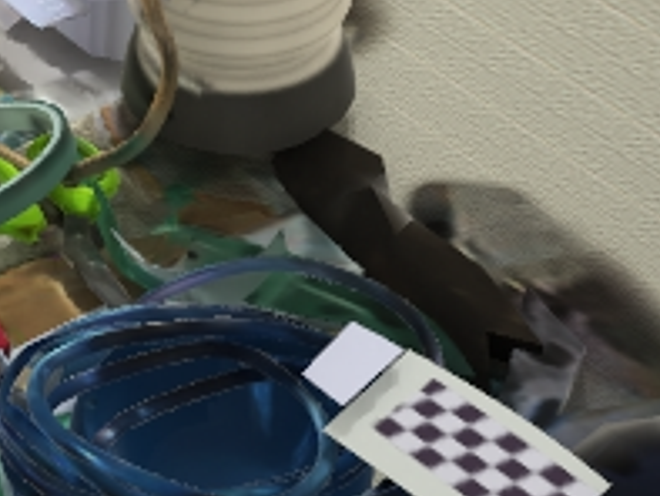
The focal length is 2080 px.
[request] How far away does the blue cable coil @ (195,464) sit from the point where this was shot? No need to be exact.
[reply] About 67 cm from the camera.
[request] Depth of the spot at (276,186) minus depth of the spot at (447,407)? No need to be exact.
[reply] Close to 20 cm.
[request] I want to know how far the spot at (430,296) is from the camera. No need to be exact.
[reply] That's 74 cm.
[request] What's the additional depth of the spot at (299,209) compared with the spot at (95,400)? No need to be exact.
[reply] My estimate is 14 cm.
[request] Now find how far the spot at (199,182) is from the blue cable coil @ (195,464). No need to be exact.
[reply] They're about 15 cm apart.
